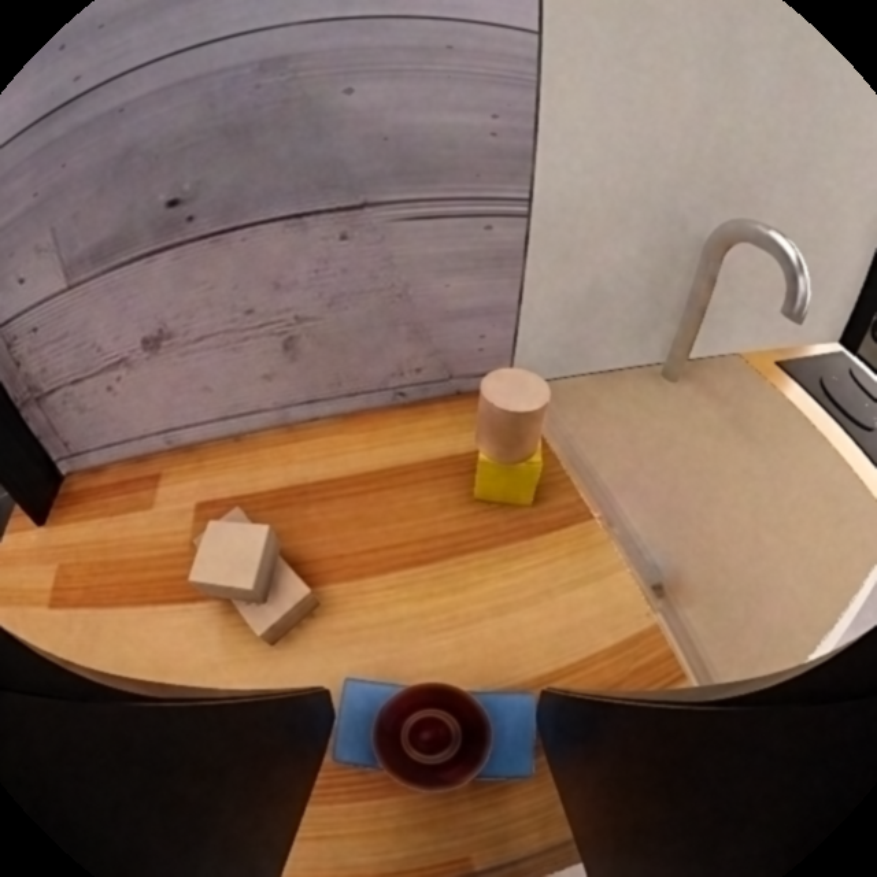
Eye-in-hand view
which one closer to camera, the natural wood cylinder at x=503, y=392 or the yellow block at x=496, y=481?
Looks like the natural wood cylinder.

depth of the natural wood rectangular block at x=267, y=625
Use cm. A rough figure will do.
Its depth is about 12 cm.

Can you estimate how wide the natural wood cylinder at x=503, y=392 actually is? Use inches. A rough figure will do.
Roughly 1 in.

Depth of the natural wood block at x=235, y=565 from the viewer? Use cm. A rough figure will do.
Its depth is about 12 cm.

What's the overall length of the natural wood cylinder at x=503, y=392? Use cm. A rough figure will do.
Estimated 4 cm.

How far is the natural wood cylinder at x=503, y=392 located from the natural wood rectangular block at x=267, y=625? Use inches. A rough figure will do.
Straight line: 5 in.

